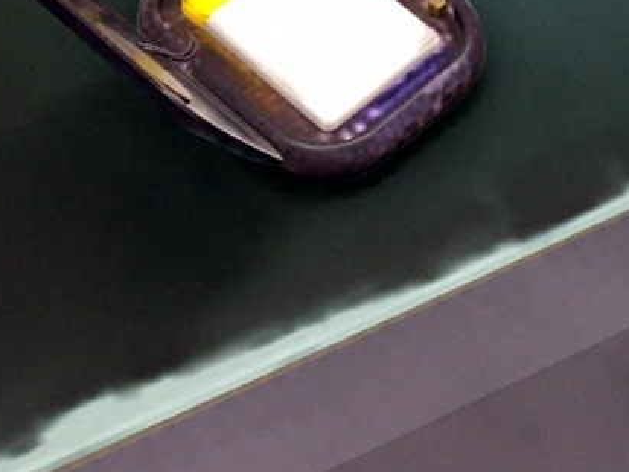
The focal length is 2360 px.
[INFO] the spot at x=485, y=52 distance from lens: 14.5 in
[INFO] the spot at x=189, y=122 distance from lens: 12.6 in
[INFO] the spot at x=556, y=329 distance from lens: 48.4 in
